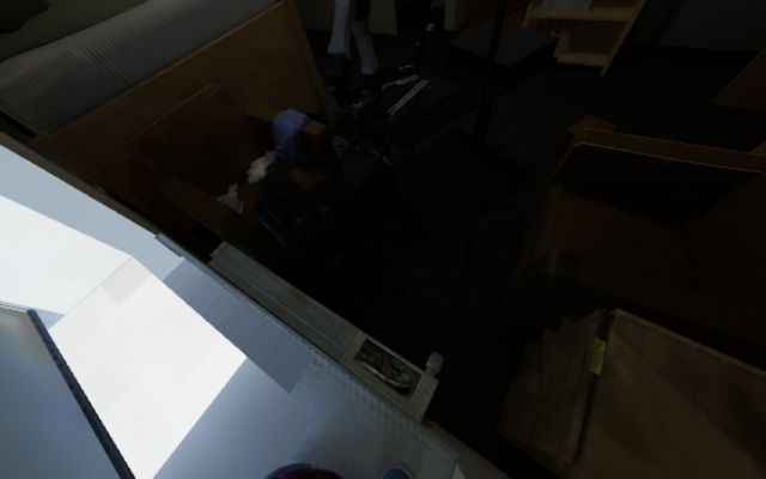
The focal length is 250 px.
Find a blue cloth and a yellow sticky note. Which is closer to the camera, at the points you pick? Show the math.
Blue cloth: at (286, 131), depth ≈ 137.9 cm
Yellow sticky note: at (596, 358), depth ≈ 60.5 cm
Compare the depths: 60.5 < 137.9
Answer: yellow sticky note
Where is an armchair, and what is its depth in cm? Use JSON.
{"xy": [199, 152], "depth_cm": 137.5}
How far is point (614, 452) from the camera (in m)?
0.52
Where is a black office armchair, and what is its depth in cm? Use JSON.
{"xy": [315, 231], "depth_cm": 89.6}
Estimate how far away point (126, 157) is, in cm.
131.0
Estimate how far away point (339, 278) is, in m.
1.61
